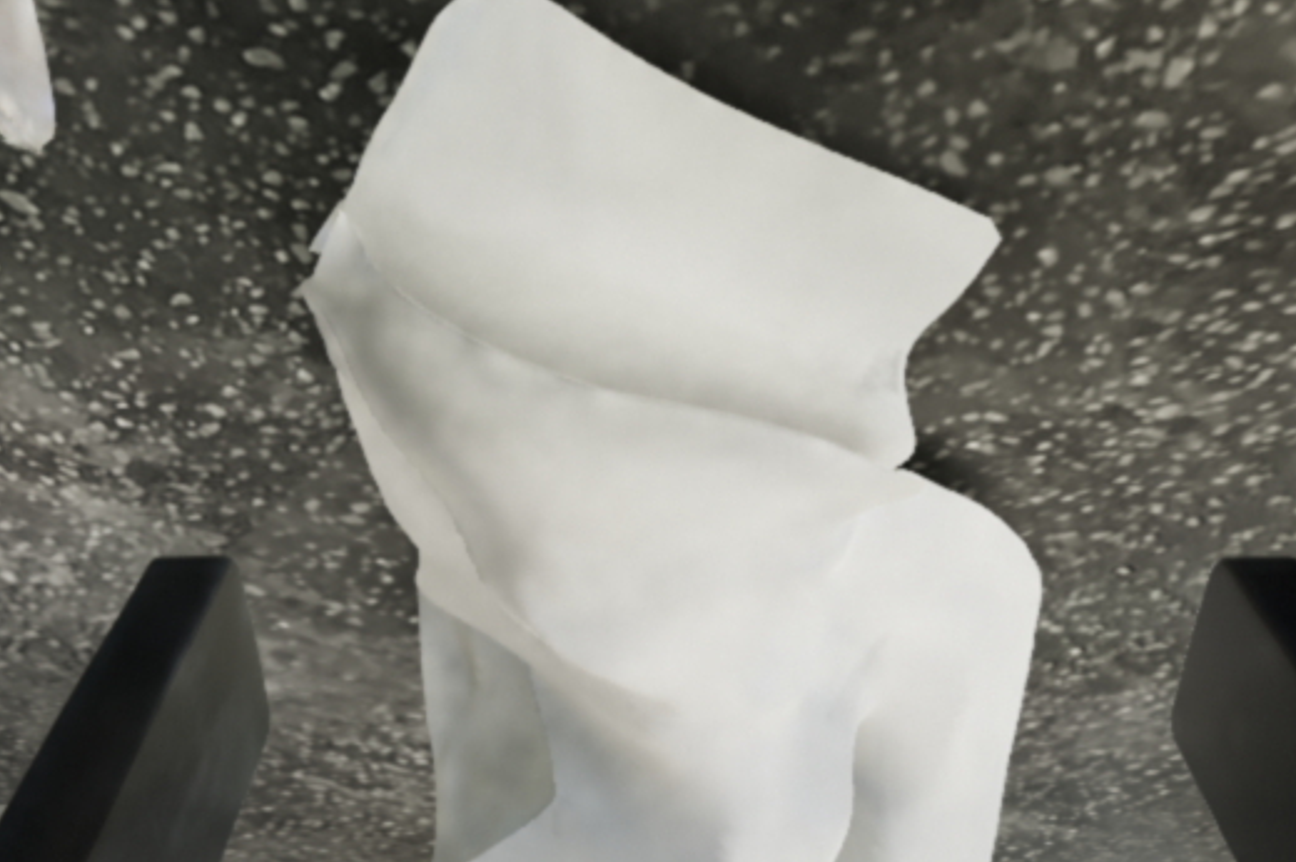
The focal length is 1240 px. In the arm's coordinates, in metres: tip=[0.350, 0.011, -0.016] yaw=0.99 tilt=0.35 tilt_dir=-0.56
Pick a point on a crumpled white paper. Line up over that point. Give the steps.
Crumpled white paper: at (813, 671)
Spot straight below the gripper: (712, 504)
Gap right in the picture ≈ 0.016 m
Gap up in the picture ≈ -0.042 m
Picture right, in the arm's axes = (cos(yaw), sin(yaw)) = (cos(0.99), sin(0.99)) = (0.549, 0.836)
Picture up, in the arm's axes = (-sin(yaw), cos(yaw)) = (-0.836, 0.549)
Move = gap right × picture right + gap up × picture up = 0.016 × (0.549, 0.836) + (-0.042) × (-0.836, 0.549) = (0.044, -0.010) m
New position = tip + move = (0.350, 0.011) + (0.044, -0.010) = (0.394, 0.001) m
Distance to move = √(0.044² + (-0.010)²) = 0.045 m
Lined up to begin with (within 0.02 m)? 0.045 ≥ 0.02, so no
